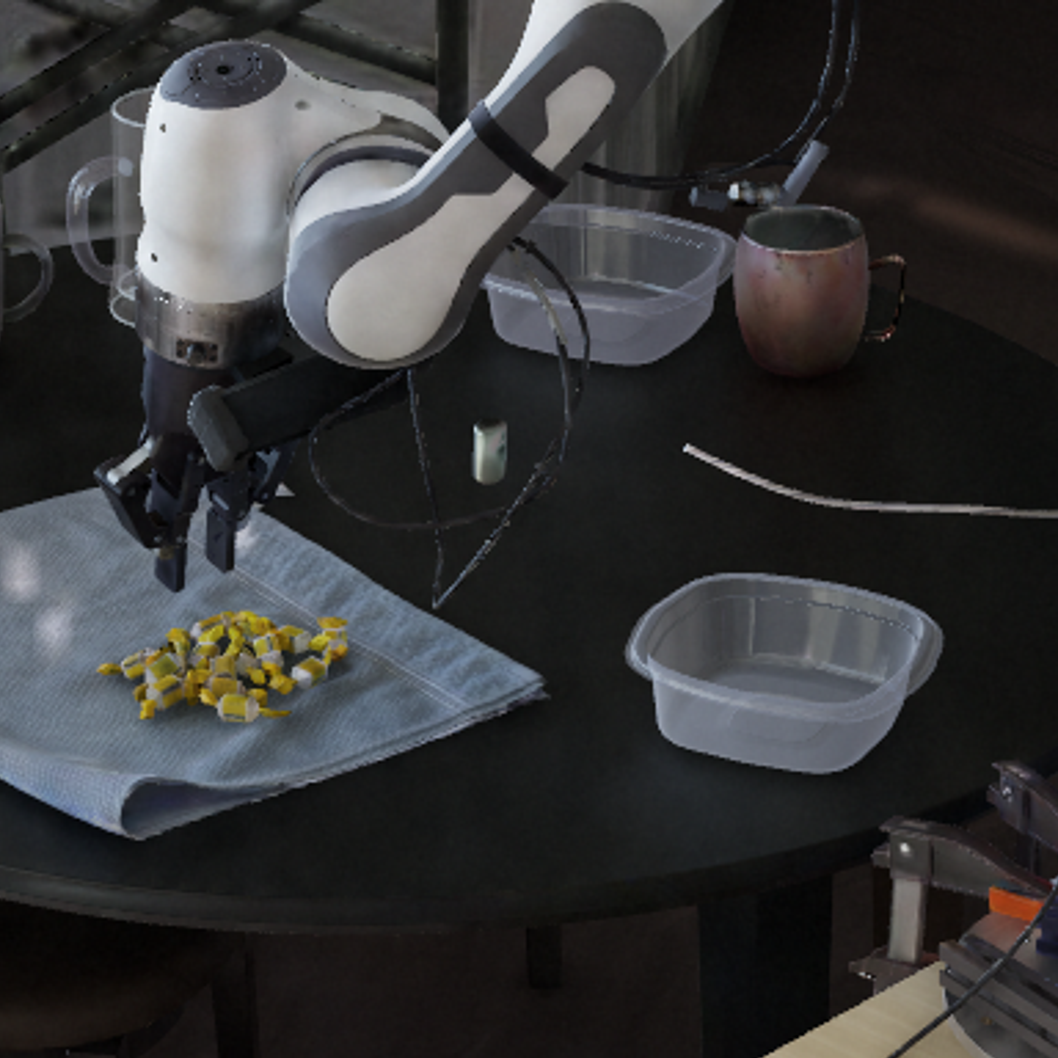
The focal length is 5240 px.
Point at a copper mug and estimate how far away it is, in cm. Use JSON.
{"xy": [797, 249], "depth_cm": 364.6}
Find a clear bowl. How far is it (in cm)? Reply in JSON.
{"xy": [814, 706], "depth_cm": 302.7}
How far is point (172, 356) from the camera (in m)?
2.99
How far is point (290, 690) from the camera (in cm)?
315.5
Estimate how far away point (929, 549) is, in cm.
334.7
